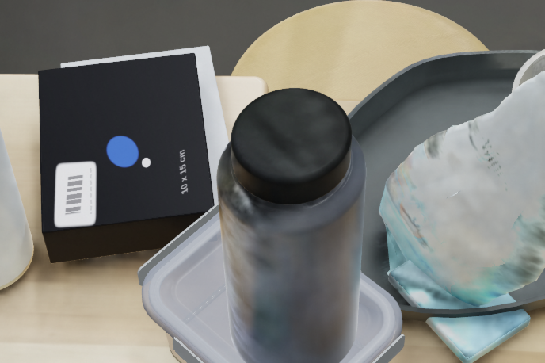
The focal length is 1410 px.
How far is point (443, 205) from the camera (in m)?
0.94
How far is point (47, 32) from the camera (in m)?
2.54
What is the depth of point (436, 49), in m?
1.42
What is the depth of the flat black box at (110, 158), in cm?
104.9
